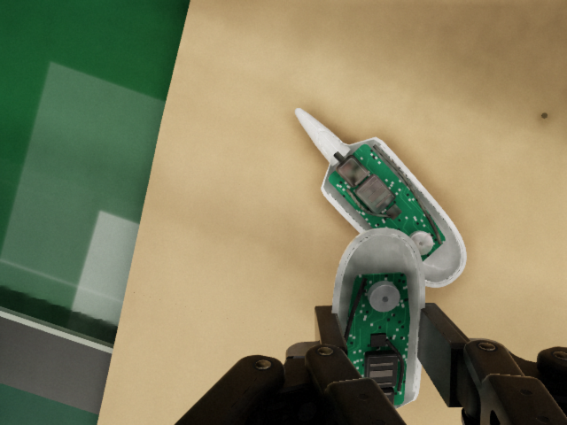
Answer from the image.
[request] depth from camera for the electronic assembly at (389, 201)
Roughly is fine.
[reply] About 19 cm from the camera.
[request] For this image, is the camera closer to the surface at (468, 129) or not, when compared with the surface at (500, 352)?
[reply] nope
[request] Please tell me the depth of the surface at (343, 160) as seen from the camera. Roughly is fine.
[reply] The surface at (343, 160) sits about 19 cm away.
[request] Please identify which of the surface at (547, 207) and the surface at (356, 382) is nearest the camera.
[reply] It looks like the surface at (356, 382) is nearer.
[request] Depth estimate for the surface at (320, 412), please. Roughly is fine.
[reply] Looks like 12 cm.
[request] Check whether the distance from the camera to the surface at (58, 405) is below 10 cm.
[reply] nope
